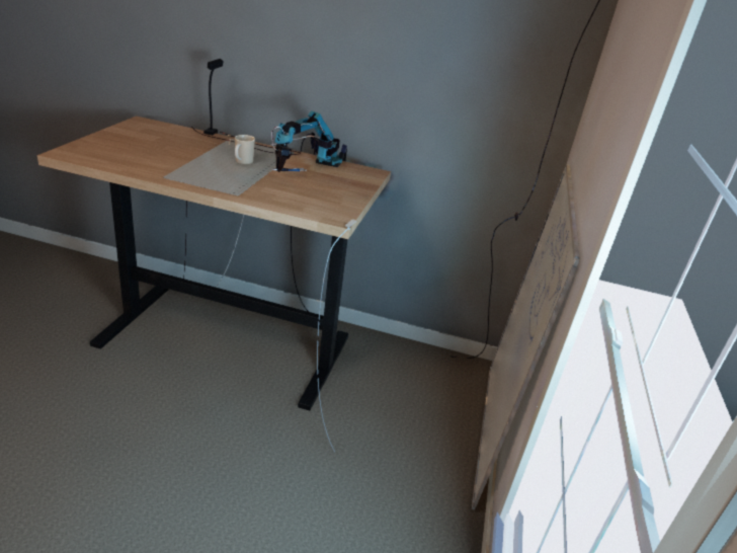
Query: At what distance from the camera does the mug near (243,149) appear? Give it in cm. Reply in plain English.
Result: 231 cm or so.
Query: What depth does the camera see the whiteboard near (544,281) at? Give it in cm. Reply in plain English.
Result: The depth is 204 cm.
Query: Distance from camera: which is greater, the grey cutting mat near (216,164) or the spot at (530,383)? Reply in plain English.
Result: Farther: the grey cutting mat near (216,164)
Query: What is the distance between the camera and the spot at (184,419)? Give it in cm. Reply in plain English.
Result: Roughly 234 cm from the viewpoint.
Query: At what distance from the camera does the spot at (119,451) appear? Give it in cm. Reply in plain English.
Result: Estimated at 217 cm.
Query: Which is more close to camera, the spot at (147,200) or the spot at (347,515)? Reply in plain English.
Result: The spot at (347,515) is nearer the lens.
Query: What distance is the spot at (61,67) from the camera at? Give it in cm. Reply in plain English.
Result: Its depth is about 281 cm.
